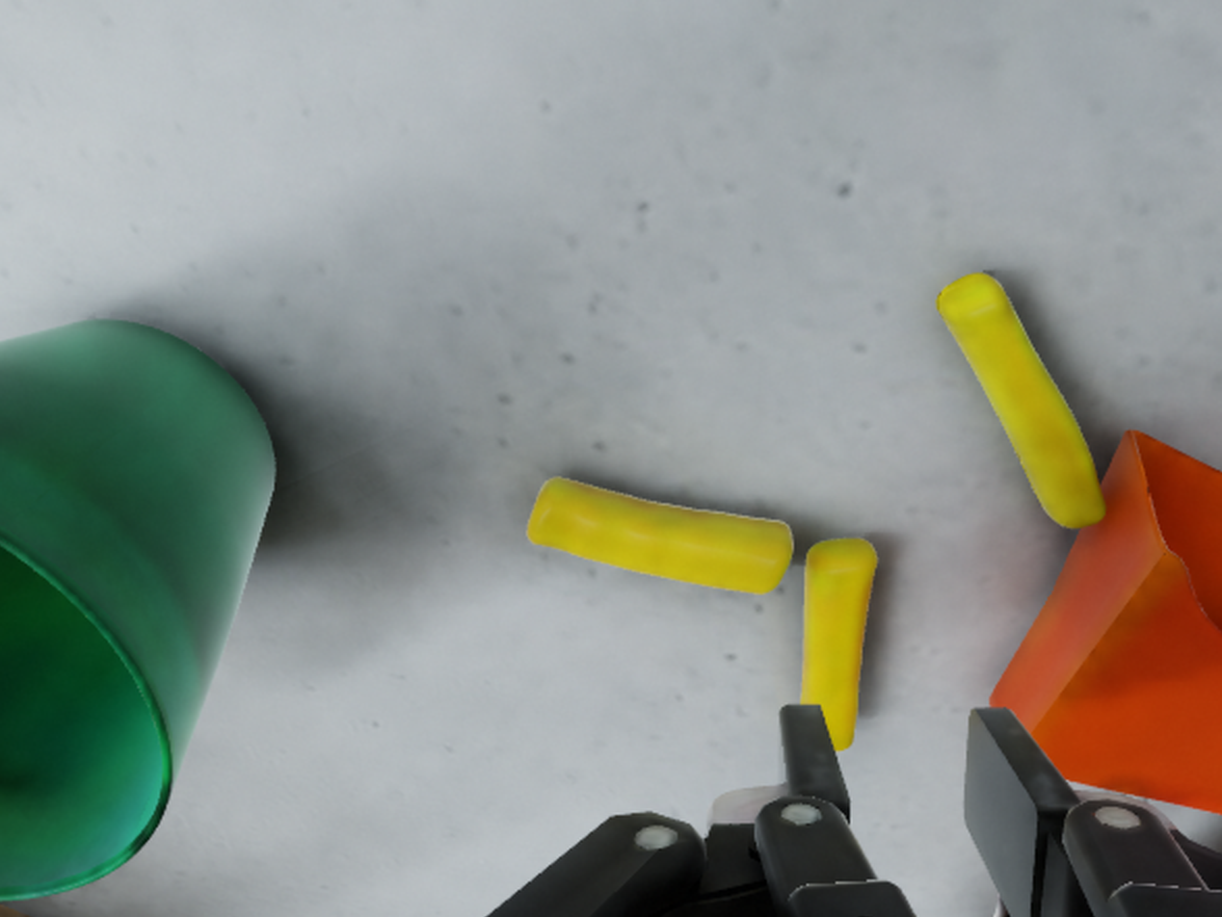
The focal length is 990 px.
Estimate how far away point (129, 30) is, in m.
0.160
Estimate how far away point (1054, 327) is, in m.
0.183
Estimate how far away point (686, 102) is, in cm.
16.4
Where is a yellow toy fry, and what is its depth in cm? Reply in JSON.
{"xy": [1033, 429], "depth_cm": 18.6}
